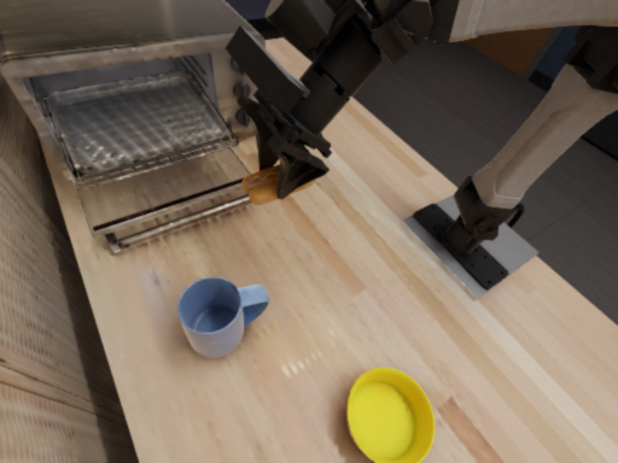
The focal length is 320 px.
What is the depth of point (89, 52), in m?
0.494
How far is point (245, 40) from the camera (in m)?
0.298
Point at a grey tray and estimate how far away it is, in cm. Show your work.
Position in the image: (126, 107)
Edge pixels: (61, 136), (205, 96)
Span in pixels = sqrt((205 - 61)^2 + (136 - 96)^2) = 149 px
Actual span: about 25.3 cm
Depth = focal length * actual span / span in pixels = 320 * 25.3 / 149 = 54.3 cm
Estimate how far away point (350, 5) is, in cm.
28.8
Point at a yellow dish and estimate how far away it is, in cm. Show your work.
Position in the image: (396, 435)
Edge pixels: (346, 415), (433, 415)
Span in pixels = 433 - 346 = 87 px
Actual span: about 11.4 cm
Depth = focal length * actual span / span in pixels = 320 * 11.4 / 87 = 41.9 cm
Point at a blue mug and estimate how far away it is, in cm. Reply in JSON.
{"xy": [207, 306], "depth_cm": 49.5}
